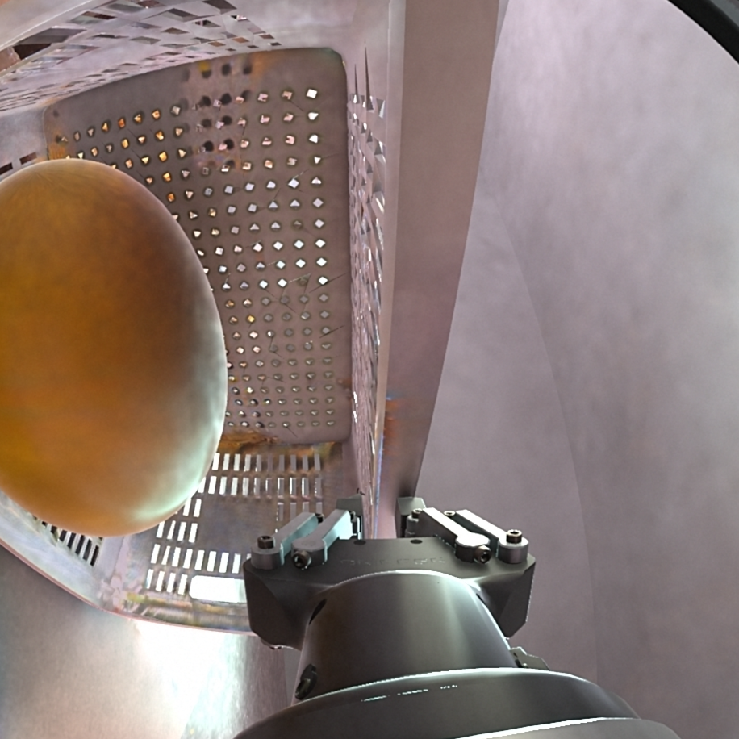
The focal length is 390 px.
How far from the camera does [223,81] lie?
256mm

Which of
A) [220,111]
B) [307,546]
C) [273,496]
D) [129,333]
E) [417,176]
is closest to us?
[417,176]

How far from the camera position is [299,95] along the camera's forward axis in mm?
275

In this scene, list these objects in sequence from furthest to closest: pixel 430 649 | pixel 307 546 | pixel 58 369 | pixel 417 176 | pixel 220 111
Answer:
pixel 220 111 > pixel 58 369 > pixel 307 546 > pixel 417 176 > pixel 430 649

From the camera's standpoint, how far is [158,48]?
0.153m

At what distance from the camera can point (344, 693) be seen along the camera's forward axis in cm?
3.5

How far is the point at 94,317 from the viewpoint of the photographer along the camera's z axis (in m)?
0.149

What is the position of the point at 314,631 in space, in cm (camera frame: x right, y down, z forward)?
(-1.2, 5.7, 7.2)

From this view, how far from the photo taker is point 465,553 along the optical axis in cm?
11.0

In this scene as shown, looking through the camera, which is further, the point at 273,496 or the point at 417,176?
the point at 273,496

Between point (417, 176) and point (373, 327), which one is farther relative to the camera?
point (373, 327)

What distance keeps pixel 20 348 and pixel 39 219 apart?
0.059 m

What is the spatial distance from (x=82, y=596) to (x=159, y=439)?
314mm

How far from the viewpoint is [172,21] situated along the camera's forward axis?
105 mm

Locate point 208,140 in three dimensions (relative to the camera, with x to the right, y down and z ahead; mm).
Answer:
(-145, -205, 292)

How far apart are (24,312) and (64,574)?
336 millimetres

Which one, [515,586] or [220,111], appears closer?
[515,586]

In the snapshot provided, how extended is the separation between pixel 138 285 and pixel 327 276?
24.9cm

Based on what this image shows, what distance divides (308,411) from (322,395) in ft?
0.109

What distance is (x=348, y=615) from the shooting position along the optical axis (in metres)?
0.069

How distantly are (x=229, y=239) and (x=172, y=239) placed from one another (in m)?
0.178

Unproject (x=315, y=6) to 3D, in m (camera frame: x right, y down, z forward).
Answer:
(-0.025, -0.161, 0.121)

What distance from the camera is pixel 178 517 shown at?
457 millimetres
